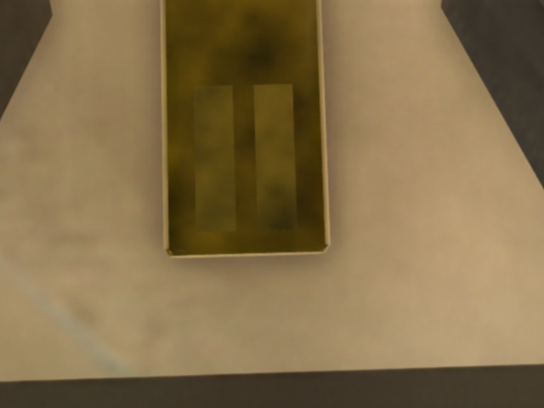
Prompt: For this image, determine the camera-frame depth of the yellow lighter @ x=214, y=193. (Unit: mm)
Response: about 98 mm

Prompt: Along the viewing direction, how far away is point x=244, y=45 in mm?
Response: about 101 mm

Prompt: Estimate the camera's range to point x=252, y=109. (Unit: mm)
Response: about 100 mm

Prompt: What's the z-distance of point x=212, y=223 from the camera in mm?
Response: about 98 mm

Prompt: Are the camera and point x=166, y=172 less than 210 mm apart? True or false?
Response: true

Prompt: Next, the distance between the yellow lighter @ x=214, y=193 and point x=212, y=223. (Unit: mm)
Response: about 4 mm

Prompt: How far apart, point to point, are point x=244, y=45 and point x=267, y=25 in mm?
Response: about 4 mm

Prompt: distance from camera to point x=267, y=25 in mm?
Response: about 101 mm

